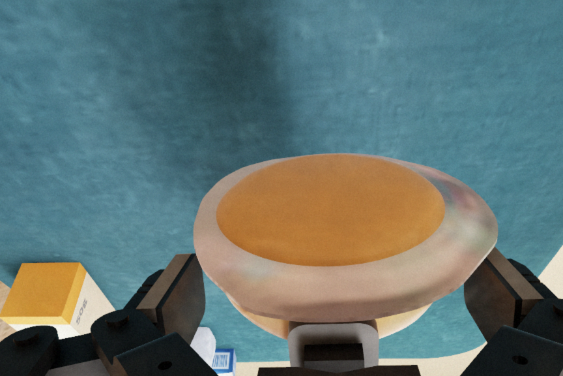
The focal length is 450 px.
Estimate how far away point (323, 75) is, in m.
0.327
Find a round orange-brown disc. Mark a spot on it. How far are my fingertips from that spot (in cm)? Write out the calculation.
Where the fingertips would meet: at (330, 267), depth: about 15.4 cm
Round orange-brown disc: at (412, 250), depth: about 11.2 cm
Forward = object depth - fingertip depth = 11.2 - 15.4 = -4.2 cm
Right of the fingertips: about 1.7 cm
Down from the fingertips: about -1.2 cm
Straight-line distance = sqrt(forward^2 + right^2 + down^2) = sqrt((-4.2)^2 + 1.7^2 + (-1.2)^2) = 4.7 cm
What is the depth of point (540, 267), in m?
0.576
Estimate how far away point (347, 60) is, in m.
0.316
